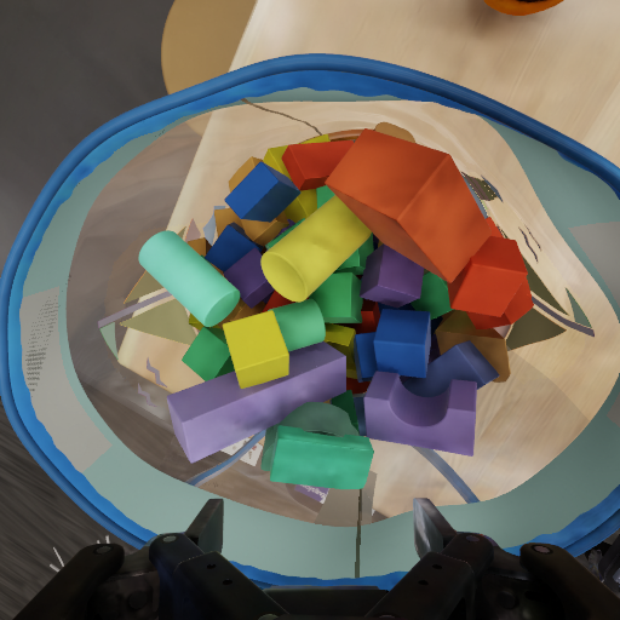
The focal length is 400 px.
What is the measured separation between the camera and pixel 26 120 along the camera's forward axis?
1.56m

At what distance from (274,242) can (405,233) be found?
0.13 m

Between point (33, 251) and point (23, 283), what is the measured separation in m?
0.02

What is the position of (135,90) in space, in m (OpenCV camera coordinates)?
(-0.634, -0.796, 1.461)

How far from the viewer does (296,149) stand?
345 mm

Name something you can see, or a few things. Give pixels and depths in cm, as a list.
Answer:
- green half round block (333, 417): 29.8 cm
- green rectangular block (308, 468): 27.2 cm
- yellow cube (263, 357): 26.1 cm
- long purple brick (316, 374): 30.7 cm
- green cylinder (174, 271): 29.0 cm
- yellow cylinder (315, 241): 25.4 cm

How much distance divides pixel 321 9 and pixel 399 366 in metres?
0.37

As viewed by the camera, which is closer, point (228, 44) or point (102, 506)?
point (102, 506)

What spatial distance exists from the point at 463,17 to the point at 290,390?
0.39m

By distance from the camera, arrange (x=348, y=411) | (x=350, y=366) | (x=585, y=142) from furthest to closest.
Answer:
(x=585, y=142)
(x=350, y=366)
(x=348, y=411)

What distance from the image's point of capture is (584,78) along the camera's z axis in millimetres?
383

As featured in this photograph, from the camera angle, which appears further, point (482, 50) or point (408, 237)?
point (482, 50)

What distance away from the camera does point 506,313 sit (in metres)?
0.29

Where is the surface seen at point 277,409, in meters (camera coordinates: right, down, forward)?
(-0.024, 0.073, 0.296)

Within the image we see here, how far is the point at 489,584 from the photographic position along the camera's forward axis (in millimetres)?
120

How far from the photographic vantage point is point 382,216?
0.677 feet

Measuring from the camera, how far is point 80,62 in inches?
58.34

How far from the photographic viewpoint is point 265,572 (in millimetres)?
222
